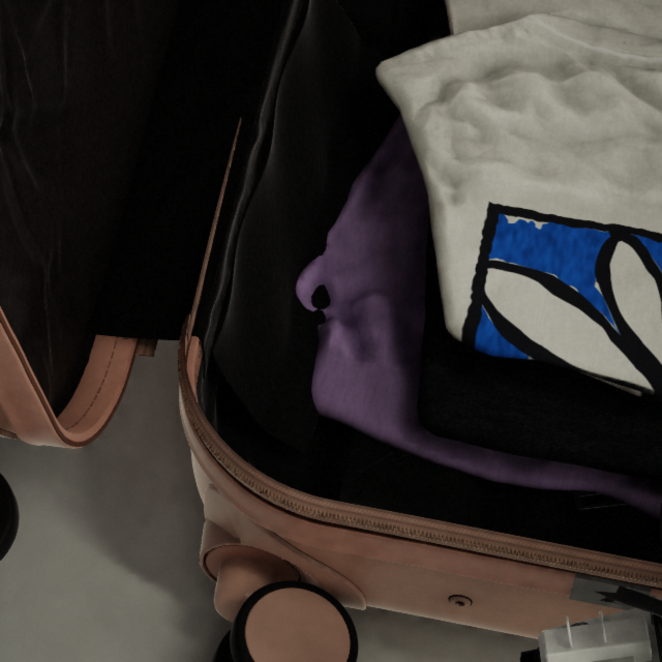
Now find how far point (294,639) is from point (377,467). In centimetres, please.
Just about 12.0 centimetres.

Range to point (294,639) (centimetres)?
Point (294,639) sits about 100.4 centimetres away.

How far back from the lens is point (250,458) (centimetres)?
That's 109.0 centimetres.

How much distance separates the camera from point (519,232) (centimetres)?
It's 108.6 centimetres away.

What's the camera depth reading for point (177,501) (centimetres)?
Close to 110.5 centimetres.

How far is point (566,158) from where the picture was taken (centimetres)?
111.5 centimetres from the camera.

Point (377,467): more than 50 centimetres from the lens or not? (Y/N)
Y

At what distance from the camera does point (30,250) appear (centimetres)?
Around 97.5 centimetres.

